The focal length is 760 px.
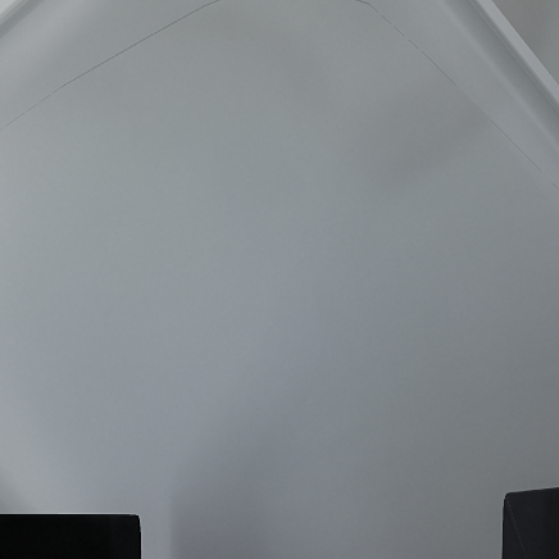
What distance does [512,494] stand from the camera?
95mm

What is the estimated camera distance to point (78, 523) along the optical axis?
74mm

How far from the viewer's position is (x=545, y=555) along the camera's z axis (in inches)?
3.25

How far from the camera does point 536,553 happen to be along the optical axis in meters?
0.086

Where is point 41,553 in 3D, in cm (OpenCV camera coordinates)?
(-2.0, 2.3, 6.4)

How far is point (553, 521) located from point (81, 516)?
0.049 m

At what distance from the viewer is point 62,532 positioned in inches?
2.72

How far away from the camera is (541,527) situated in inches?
3.30

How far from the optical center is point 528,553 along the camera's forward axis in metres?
0.088

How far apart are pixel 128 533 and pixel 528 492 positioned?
4.9cm

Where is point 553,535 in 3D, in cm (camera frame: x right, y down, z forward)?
(2.9, 2.8, 8.1)

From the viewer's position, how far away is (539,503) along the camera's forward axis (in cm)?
8.5

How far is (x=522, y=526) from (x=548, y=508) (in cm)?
1.0

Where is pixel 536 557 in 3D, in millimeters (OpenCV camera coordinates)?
(29, 32, 86)

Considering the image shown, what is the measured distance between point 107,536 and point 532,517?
0.048m

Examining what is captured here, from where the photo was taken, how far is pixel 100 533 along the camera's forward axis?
80 mm
